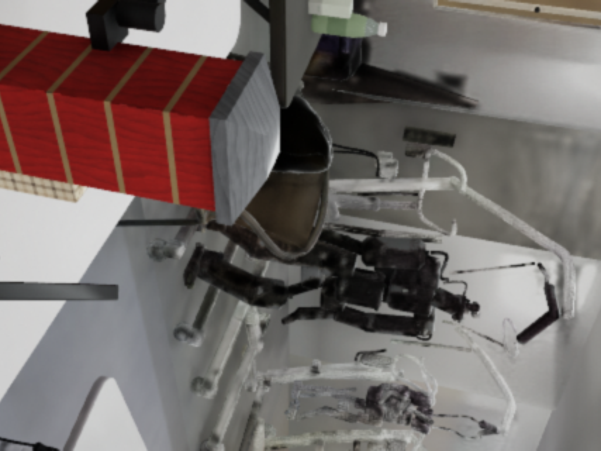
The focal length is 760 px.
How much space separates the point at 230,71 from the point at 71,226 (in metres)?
0.468

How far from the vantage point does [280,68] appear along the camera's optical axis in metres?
1.703

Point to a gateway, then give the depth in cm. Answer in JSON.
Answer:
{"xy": [37, 114], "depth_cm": 27.6}

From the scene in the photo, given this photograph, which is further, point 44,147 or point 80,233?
point 80,233

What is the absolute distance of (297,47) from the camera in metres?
1.778

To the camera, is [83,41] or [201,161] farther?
[83,41]

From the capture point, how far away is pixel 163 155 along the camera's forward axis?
0.899 ft

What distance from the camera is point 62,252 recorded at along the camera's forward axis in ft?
2.295

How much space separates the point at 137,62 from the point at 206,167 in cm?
5.0

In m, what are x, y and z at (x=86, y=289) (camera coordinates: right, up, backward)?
(-0.050, -0.015, -0.176)

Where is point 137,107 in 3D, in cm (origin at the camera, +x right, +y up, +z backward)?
(-5.7, 4.1, -26.2)

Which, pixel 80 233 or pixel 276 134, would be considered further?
pixel 80 233

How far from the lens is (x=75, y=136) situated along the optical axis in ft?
0.914

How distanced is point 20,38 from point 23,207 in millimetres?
348

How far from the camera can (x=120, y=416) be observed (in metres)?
1.214

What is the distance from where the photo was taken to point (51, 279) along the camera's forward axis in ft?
2.257

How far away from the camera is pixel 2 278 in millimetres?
607
